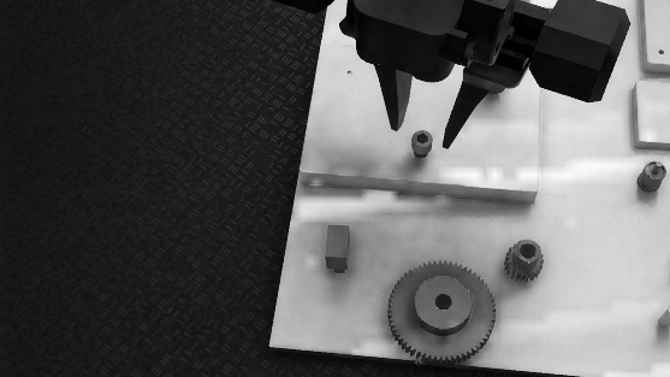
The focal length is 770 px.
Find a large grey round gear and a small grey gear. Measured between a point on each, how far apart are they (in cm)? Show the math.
Large grey round gear: pixel (426, 300), depth ≈ 44.0 cm
Small grey gear: pixel (517, 265), depth ≈ 45.7 cm
Difference across the image ≈ 5.9 cm
Depth difference = 45.7 − 44.0 = 1.7 cm
Straight-line distance = √(difference across the image² + depth difference²) = √(5.9² + 1.7²) = 6.1 cm
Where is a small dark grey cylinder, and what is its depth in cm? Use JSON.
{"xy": [653, 170], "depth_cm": 48.2}
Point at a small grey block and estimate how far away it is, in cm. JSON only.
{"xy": [341, 247], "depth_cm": 44.8}
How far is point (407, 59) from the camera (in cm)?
35.2
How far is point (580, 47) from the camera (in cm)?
37.3
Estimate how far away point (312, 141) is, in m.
0.493
